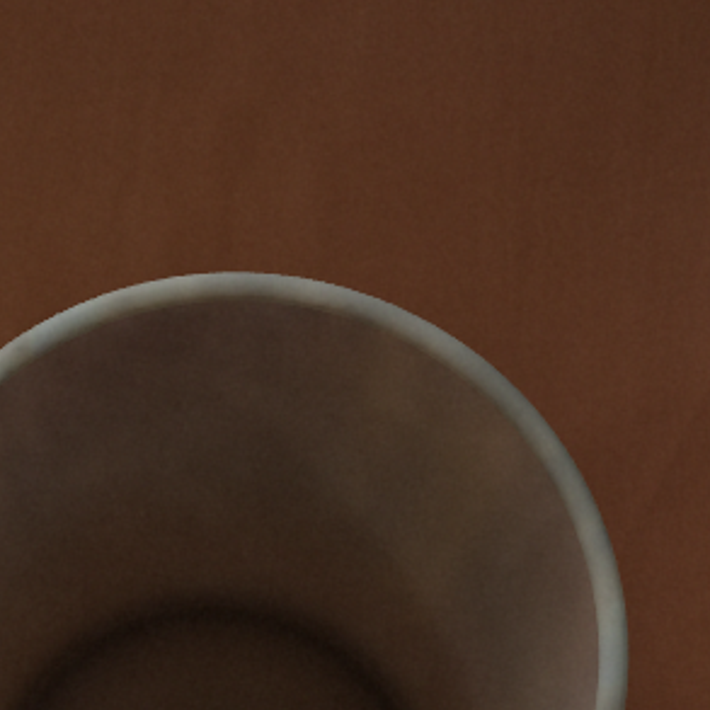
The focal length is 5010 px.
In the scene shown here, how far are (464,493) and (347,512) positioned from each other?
0.03 metres

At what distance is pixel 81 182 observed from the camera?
69.9 cm

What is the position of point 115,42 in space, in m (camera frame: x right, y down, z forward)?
(-0.034, -0.044, 0.706)

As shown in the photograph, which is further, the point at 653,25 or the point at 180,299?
the point at 653,25

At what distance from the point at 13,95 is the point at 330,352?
125mm

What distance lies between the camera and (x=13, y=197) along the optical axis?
0.70 m

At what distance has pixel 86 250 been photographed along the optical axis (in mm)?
697

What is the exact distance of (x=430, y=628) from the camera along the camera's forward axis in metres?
0.65

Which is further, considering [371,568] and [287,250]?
[287,250]

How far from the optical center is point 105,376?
0.59 m

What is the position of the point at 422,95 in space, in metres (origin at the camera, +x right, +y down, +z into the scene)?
(0.010, -0.037, 0.706)

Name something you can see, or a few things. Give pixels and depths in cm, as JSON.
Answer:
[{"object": "paper cup", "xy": [195, 599], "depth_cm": 67.5}]

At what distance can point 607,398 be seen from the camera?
69.5cm

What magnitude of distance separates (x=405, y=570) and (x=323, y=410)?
0.125ft

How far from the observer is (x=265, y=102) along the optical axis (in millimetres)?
704

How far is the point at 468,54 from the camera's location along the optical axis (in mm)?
708

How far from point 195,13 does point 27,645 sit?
4.03 inches
